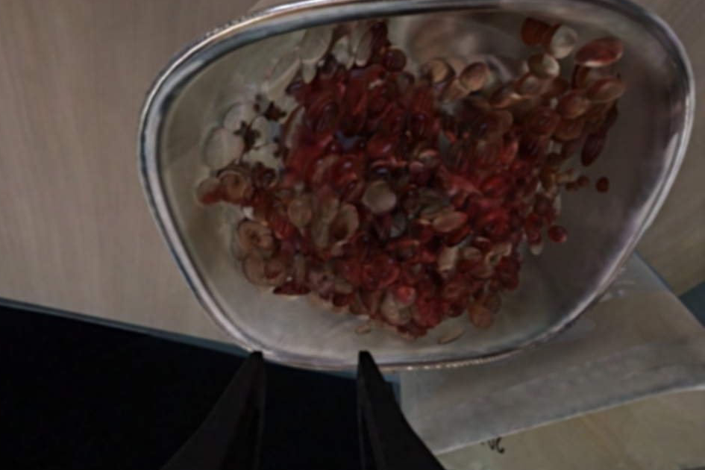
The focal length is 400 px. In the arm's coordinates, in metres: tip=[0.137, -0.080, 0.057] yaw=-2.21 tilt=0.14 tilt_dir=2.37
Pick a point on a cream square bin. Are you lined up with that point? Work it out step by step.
Cream square bin: pixel (629, 351)
Going straight down, the gripper lands at: (314, 279)
Offset right in the picture ≈ 0.126 m
Offset up in the picture ≈ -0.029 m
Picture right, in the arm's axes = (cos(yaw), sin(yaw)) = (cos(-2.21), sin(-2.21)) = (-0.597, -0.803)
Picture up, in the arm's axes = (-sin(yaw), cos(yaw)) = (0.803, -0.597)
Move = offset right × picture right + offset up × picture up = 0.126 × (-0.597, -0.803) + (-0.029) × (0.803, -0.597) = (-0.099, -0.084) m
Goal = tip + move = (0.137, -0.080) + (-0.099, -0.084) = (0.038, -0.164) m
Distance to move = √((-0.099)² + (-0.084)²) = 0.130 m
Lined up (within 0.02 m)? 0.130 ≥ 0.02, so no
